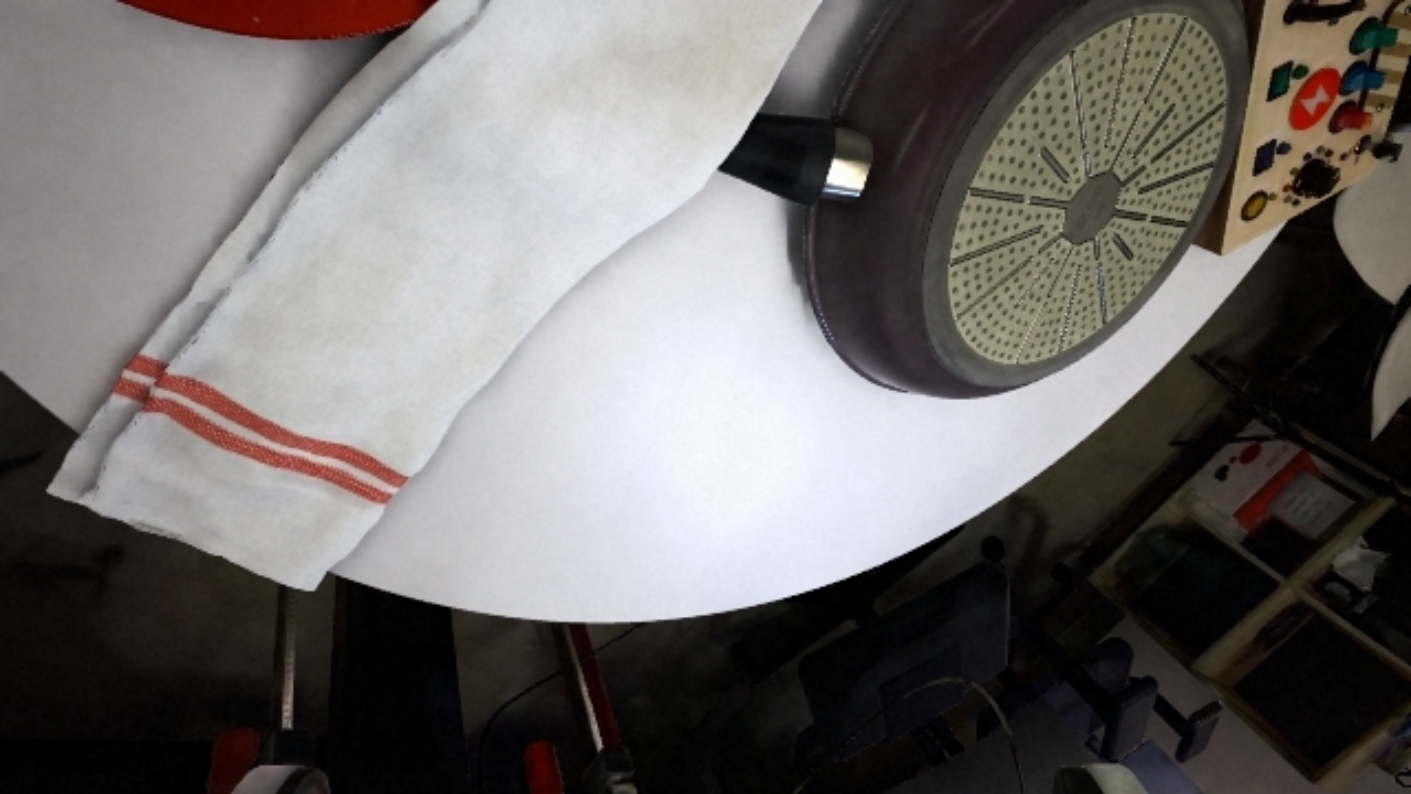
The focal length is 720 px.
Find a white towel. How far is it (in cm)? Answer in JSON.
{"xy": [234, 466], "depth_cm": 36.8}
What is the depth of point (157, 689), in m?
1.309
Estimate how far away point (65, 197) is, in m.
0.291
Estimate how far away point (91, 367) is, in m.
0.327
